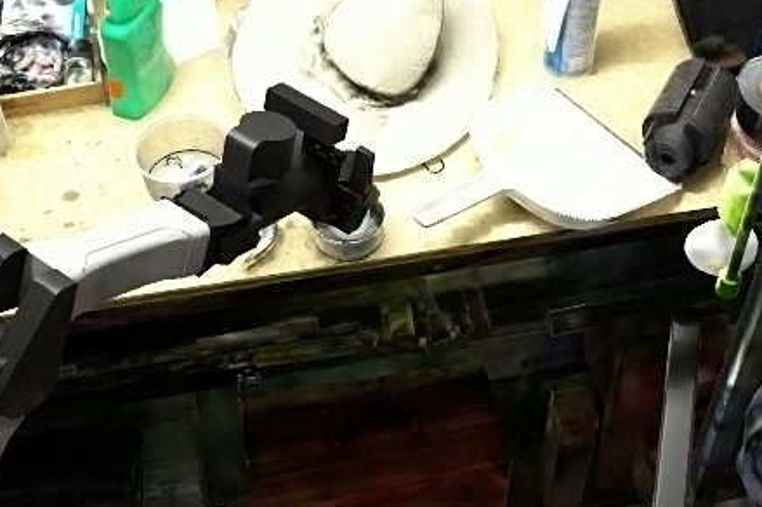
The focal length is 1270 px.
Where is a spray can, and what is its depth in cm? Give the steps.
Position in the image: (570, 13)
Opposite edges: (541, 11), (598, 19)
Span in pixels = √((598 - 541)² + (19 - 11)²) = 58 px
True span ≈ 7.4 cm
Depth = focal length · true span / span in pixels = 1270 · 7.4 / 58 = 162.0 cm
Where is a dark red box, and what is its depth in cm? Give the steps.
Position in the image: (403, 438)
Opposite edges: (248, 486), (511, 452)
Span in pixels = √((511 - 248)² + (486 - 452)²) = 265 px
True span ≈ 37.9 cm
Depth = focal length · true span / span in pixels = 1270 · 37.9 / 265 = 181.6 cm
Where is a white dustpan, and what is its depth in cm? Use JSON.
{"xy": [578, 191], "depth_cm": 156.1}
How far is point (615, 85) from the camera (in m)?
1.70
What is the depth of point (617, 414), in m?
1.94
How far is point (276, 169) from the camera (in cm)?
125.6
